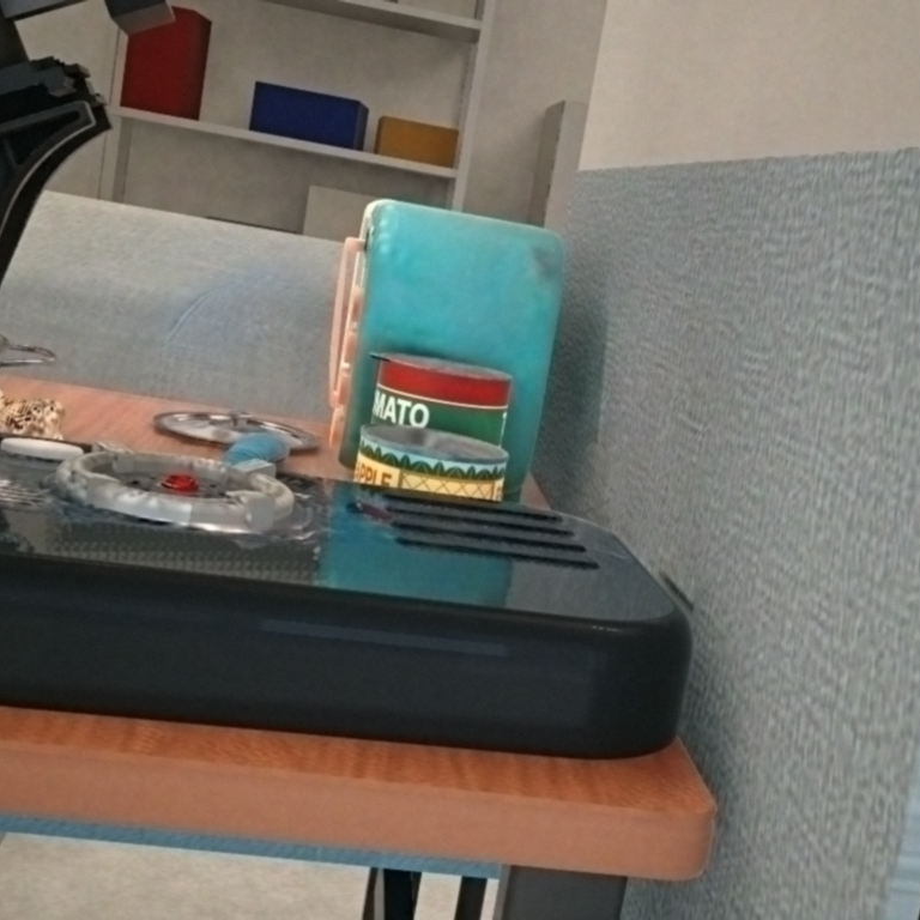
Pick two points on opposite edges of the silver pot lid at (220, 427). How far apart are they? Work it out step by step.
Real size ~ 9.8 cm
Edge pixels: (154, 424), (309, 433)
Apparent size = sqrt((309 - 154)**2 + (433 - 424)**2) = 155 px
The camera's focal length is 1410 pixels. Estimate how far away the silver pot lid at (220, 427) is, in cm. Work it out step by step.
Depth = focal length * real size / apparent size = 1410 * 9.8 / 155 = 89.1 cm
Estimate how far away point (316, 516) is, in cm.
50.3
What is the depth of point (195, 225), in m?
1.079
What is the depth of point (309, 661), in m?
0.410
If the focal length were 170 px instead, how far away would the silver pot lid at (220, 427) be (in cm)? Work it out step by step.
Depth = focal length * real size / apparent size = 170 * 9.8 / 155 = 10.7 cm
